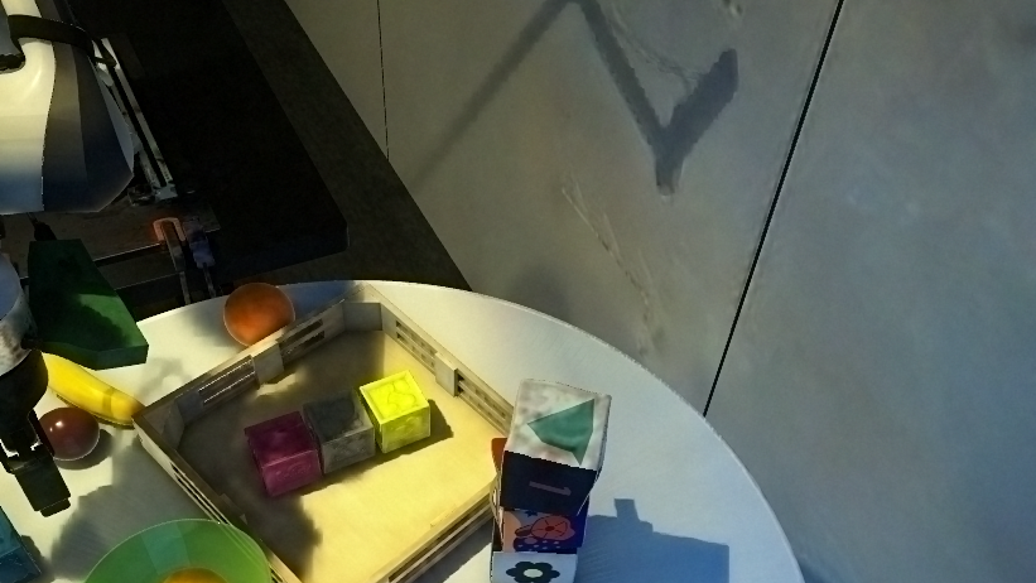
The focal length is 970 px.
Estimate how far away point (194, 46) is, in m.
1.473
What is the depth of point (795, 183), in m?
1.300
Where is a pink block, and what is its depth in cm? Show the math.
Pixel: (294, 448)
Endpoints: (271, 418), (297, 488)
Apparent size = sqrt((297 - 271)^2 + (488 - 418)^2) = 75 px
Actual size: about 7.4 cm
Distance from the camera = focal length * actual size / apparent size = 970 * 7.4 / 75 = 95.7 cm
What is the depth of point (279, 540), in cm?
93.3
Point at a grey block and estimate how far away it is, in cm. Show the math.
Pixel: (341, 438)
Endpoints: (328, 395), (353, 462)
Apparent size = sqrt((353 - 328)^2 + (462 - 395)^2) = 72 px
Actual size: about 7.4 cm
Distance from the camera = focal length * actual size / apparent size = 970 * 7.4 / 72 = 99.7 cm
